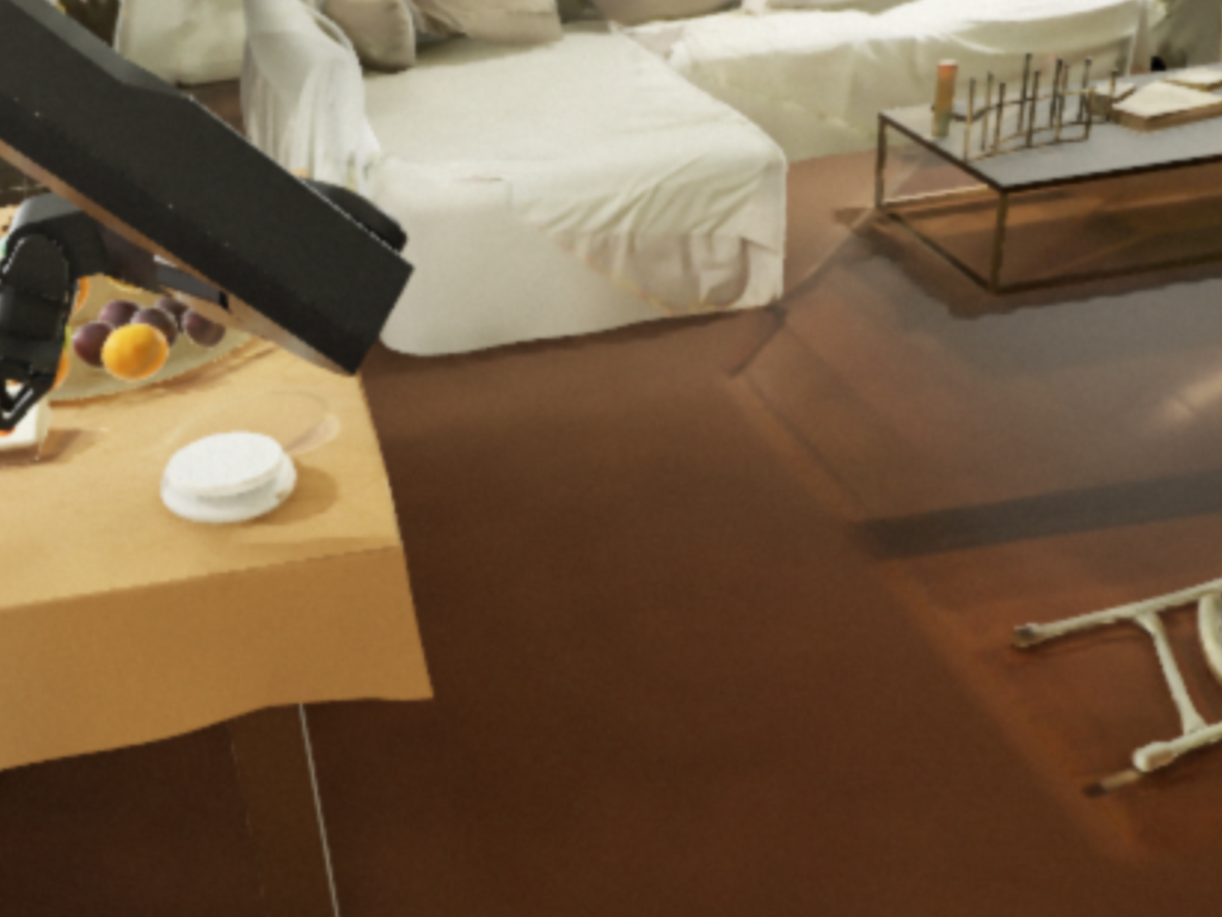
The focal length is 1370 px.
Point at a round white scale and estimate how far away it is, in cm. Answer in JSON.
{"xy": [268, 476], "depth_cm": 126.4}
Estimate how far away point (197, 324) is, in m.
1.575
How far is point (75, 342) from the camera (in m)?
1.553
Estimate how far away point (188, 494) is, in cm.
127.4
